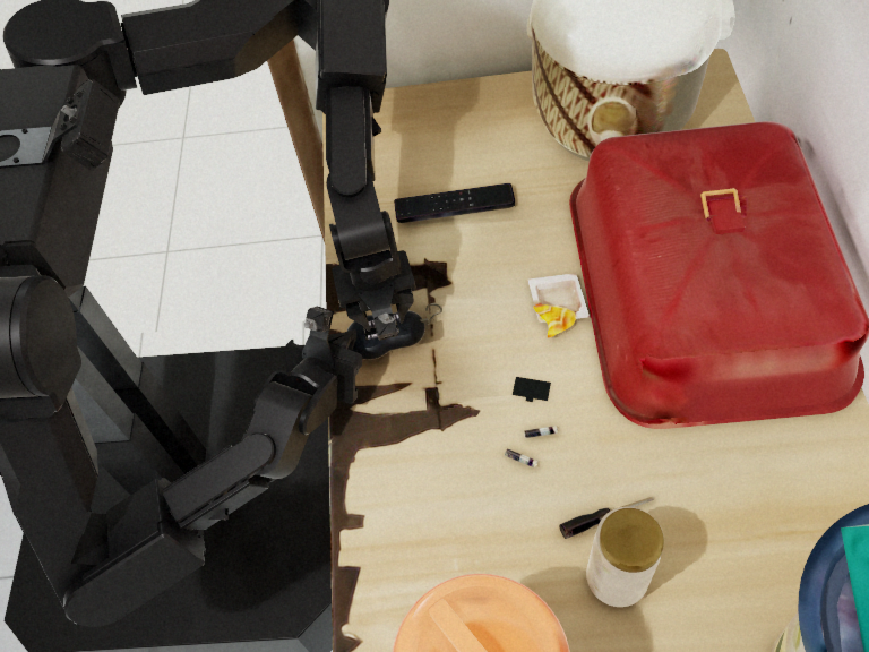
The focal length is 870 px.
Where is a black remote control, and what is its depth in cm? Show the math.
Location: (409, 213)
Edges: (394, 211), (513, 194)
Apparent size = √((513 - 394)² + (211 - 194)²) = 120 px
Physical size ≈ 18.7 cm
Depth = focal length · physical size / apparent size = 870 · 18.7 / 120 = 135.6 cm
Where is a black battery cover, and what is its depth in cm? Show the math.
Location: (527, 392)
Edges: (513, 387), (548, 393)
Apparent size = √((548 - 513)² + (393 - 387)²) = 36 px
Physical size ≈ 4.8 cm
Depth = focal length · physical size / apparent size = 870 · 4.8 / 36 = 116.0 cm
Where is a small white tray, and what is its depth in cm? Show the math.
Location: (555, 306)
Edges: (534, 309), (582, 294)
Apparent size = √((582 - 534)² + (309 - 294)²) = 50 px
Physical size ≈ 7.4 cm
Depth = focal length · physical size / apparent size = 870 · 7.4 / 50 = 128.8 cm
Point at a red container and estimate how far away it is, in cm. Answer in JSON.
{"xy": [687, 266], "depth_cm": 110.7}
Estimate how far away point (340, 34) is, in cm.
109.9
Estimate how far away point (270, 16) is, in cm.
111.3
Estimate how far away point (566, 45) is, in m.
1.228
